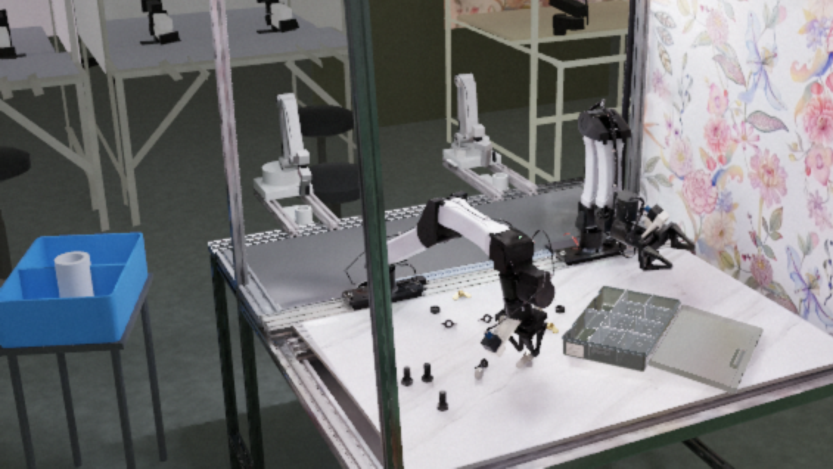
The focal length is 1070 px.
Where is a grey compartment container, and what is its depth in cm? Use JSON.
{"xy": [686, 332], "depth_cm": 247.2}
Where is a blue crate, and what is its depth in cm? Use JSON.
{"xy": [36, 301], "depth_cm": 269.7}
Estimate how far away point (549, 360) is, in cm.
239.7
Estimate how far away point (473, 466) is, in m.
2.033
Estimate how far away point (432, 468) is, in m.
2.015
